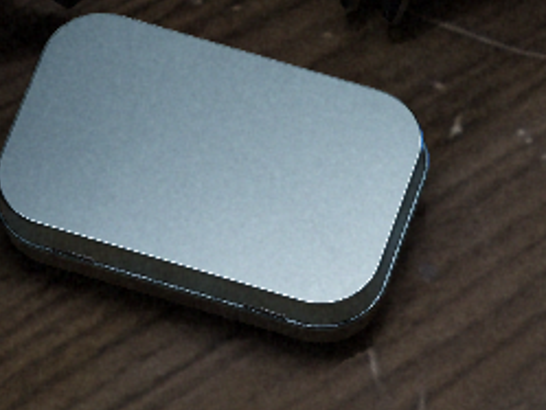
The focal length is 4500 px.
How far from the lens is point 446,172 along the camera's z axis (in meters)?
1.09

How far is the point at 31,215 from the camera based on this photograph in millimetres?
1065

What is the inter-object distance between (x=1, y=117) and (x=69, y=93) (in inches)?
1.14

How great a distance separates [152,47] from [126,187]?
38 mm

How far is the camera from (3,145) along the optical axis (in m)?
1.07

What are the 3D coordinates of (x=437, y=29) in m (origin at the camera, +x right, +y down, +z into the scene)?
(0.041, -0.043, 1.110)

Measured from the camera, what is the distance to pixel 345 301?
105.3 centimetres

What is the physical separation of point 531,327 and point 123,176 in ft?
0.34

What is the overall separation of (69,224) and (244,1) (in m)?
0.09

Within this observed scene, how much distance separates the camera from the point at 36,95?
3.542 ft

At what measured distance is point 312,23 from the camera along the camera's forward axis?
3.648ft

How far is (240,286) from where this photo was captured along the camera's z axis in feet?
3.46

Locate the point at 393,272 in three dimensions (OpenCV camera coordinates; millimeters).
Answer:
(29, 16, 1080)

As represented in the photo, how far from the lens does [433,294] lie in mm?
1077

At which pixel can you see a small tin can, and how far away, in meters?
[277, 178], 1.068 meters
